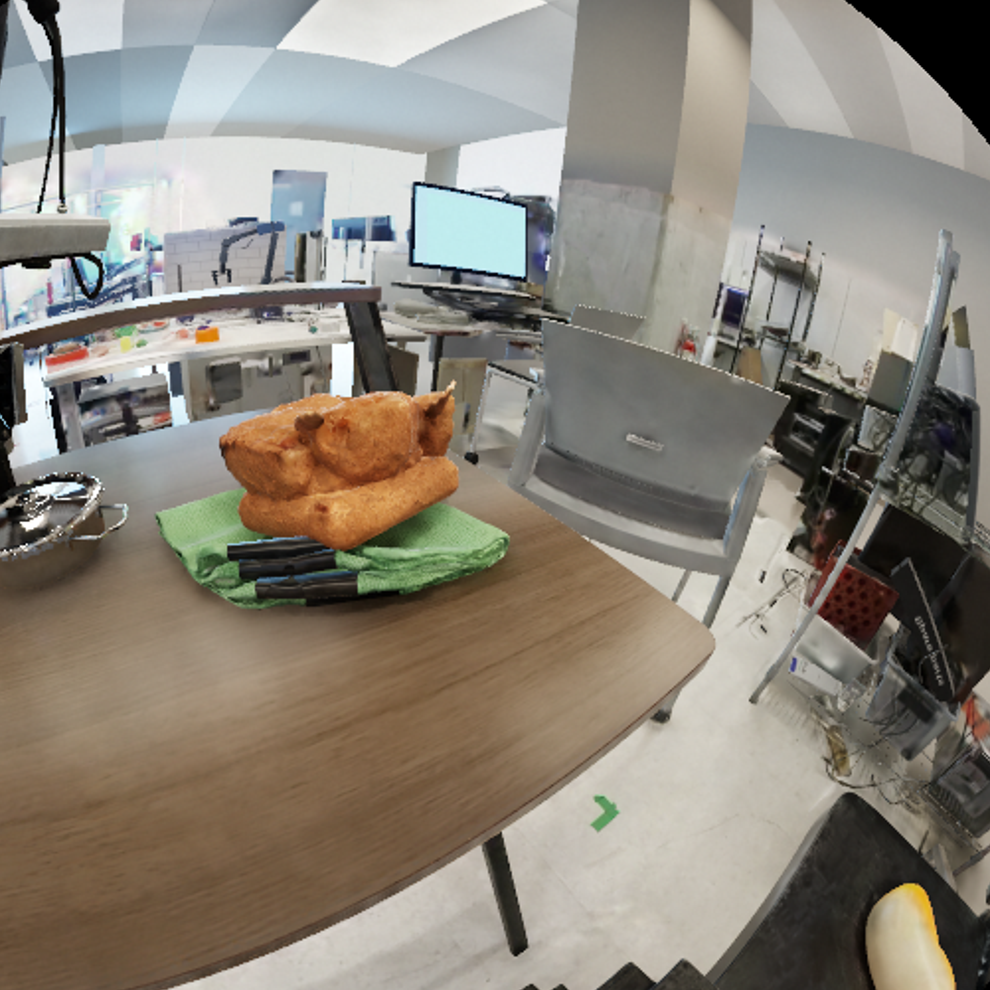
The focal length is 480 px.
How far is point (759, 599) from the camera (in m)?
1.494
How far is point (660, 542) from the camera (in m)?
0.820
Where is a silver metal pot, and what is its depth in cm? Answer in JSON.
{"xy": [72, 544], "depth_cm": 22.1}
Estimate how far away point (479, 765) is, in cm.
16.9
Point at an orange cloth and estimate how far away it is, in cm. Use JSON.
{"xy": [330, 471], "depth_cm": 21.7}
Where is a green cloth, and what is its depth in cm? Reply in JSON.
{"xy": [330, 579], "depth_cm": 21.8}
